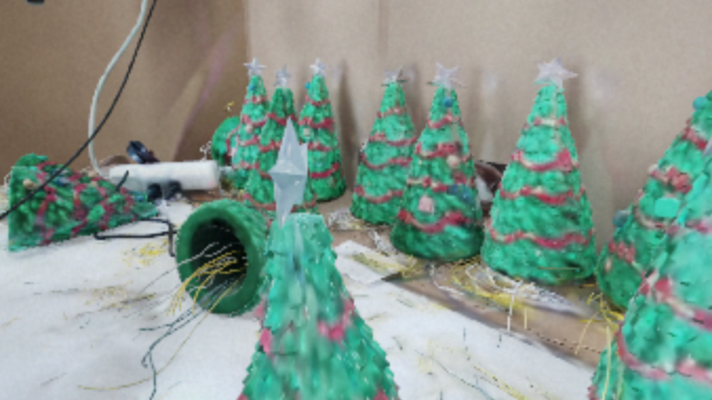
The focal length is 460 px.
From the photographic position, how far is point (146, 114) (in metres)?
1.077

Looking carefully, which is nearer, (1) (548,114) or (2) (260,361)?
(2) (260,361)

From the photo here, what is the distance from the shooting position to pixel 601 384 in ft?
0.784

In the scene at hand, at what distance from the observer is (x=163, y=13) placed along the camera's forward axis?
3.463 feet

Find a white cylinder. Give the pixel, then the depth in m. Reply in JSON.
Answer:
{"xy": [173, 182], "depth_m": 0.691}

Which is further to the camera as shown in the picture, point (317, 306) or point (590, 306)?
point (590, 306)

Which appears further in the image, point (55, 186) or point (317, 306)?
point (55, 186)

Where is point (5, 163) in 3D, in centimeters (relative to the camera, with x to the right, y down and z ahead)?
(-71.5, -7.4, 91.8)

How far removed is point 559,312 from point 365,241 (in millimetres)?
225

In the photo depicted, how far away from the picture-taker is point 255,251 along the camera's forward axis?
375mm

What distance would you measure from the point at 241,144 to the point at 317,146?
0.435 feet

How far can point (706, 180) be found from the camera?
20.8cm

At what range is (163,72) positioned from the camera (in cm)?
108.2

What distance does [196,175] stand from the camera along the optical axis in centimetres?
68.3

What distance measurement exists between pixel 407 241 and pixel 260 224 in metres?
0.165

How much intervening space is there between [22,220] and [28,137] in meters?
0.533

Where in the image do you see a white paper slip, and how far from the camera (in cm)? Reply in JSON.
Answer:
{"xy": [357, 270], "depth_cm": 46.3}

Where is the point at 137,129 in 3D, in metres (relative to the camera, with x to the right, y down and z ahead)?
(-0.513, -0.165, 1.071)

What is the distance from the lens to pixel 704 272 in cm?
20.1
